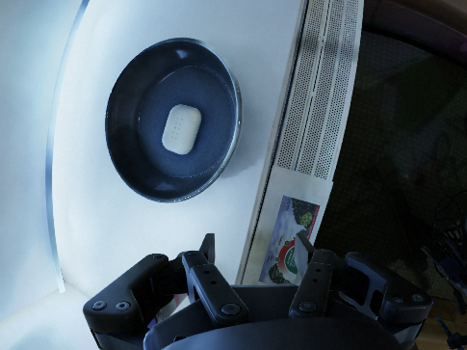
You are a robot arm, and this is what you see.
Q1. remaining end effector advance to the dark blue bowl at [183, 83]? (in cm) Just the number.
A1. 12.2

Q2. remaining end effector advance to the white rounded box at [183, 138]? (in cm) Just the number.
A2. 10.9

Q3. remaining end effector advance to pixel [213, 180]? (in cm) Just the number.
A3. 6.2

Q4. remaining end effector advance to pixel [272, 3]? (in cm) Just the number.
A4. 10.9

Q5. Quick one: in the hand's frame, is the white rounded box up or down from the tool line, and how far? (in cm) Just the number. Use signs: + is up.
A5. 8.9

Q6. which direction should the robot hand go, and how much, to face pixel [213, 180] straight on
(in cm) Just the number. Positive means right and up.
A6. -3.8, 4.1

